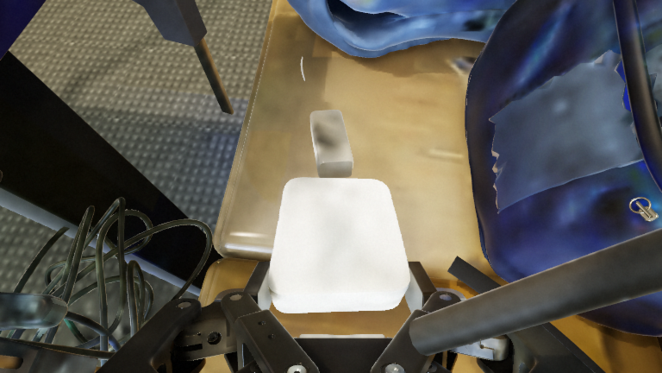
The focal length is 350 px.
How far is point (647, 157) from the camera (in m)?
0.239
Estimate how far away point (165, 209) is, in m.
0.448
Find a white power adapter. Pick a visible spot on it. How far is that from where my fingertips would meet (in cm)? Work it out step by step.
Where the fingertips would meet: pixel (338, 273), depth ≈ 19.6 cm
White power adapter: pixel (339, 241), depth ≈ 18.9 cm
Forward = object depth - fingertip depth = 18.9 - 19.6 = -0.7 cm
Right of the fingertips ≈ 0.0 cm
Down from the fingertips ≈ -1.9 cm
Straight-line distance = sqrt(forward^2 + right^2 + down^2) = sqrt((-0.7)^2 + 0.0^2 + (-1.9)^2) = 2.0 cm
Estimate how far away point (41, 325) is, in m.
0.157
